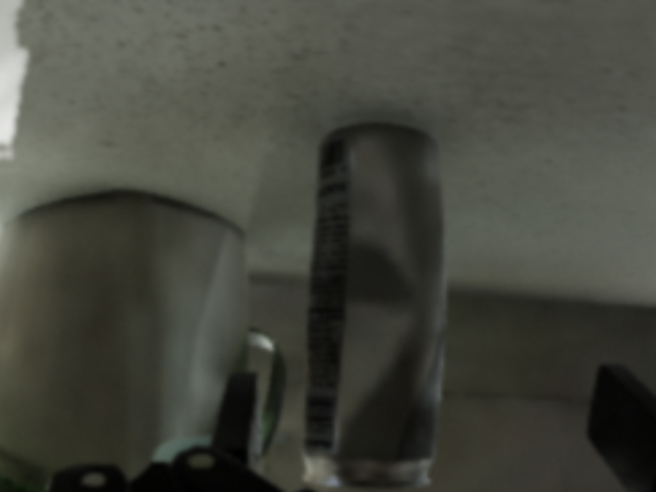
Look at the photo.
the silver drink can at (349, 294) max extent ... 15.3cm
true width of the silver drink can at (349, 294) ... 5.8cm
